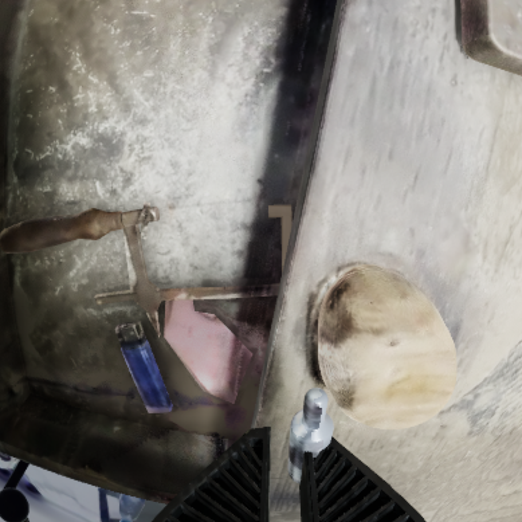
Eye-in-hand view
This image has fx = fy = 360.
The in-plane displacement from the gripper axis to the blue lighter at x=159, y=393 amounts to 10.8 centimetres to the left and 11.8 centimetres down.
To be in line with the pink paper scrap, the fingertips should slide 5.5 centimetres to the left.
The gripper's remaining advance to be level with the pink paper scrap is 17.3 centimetres.
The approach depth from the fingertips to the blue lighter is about 16.3 centimetres.
